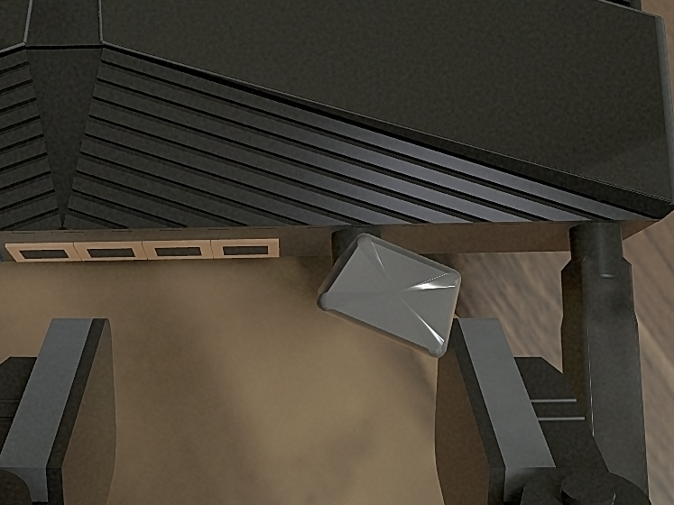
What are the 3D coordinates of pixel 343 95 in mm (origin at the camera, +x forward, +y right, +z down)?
(286, 1, -33)

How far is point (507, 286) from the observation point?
373mm

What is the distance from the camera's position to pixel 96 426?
0.157 meters

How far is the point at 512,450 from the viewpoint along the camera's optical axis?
13.9 centimetres

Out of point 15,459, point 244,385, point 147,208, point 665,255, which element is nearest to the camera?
point 15,459

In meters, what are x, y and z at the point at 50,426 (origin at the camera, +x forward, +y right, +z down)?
(0.141, -0.030, 0.018)

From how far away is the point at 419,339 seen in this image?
0.485ft

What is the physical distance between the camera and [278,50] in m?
0.289

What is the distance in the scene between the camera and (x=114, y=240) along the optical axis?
29.2 cm

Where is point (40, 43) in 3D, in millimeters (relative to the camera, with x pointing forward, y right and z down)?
(288, -64, -45)

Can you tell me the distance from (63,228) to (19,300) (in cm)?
3.5

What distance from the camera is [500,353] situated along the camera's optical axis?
159 millimetres

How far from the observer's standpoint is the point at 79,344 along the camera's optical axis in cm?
15.8

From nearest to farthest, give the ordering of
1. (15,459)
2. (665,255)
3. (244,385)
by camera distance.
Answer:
1. (15,459)
2. (244,385)
3. (665,255)

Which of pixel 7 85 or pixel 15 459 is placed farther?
pixel 7 85

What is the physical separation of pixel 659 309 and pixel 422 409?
0.315 feet

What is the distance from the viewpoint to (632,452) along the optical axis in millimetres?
276

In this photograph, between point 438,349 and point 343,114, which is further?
point 343,114

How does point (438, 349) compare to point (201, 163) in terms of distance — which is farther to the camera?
point (201, 163)

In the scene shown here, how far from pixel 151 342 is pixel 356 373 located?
0.048m

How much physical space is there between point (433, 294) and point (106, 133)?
0.500 ft

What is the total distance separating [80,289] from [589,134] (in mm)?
120

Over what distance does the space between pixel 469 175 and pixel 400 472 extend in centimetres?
6.9
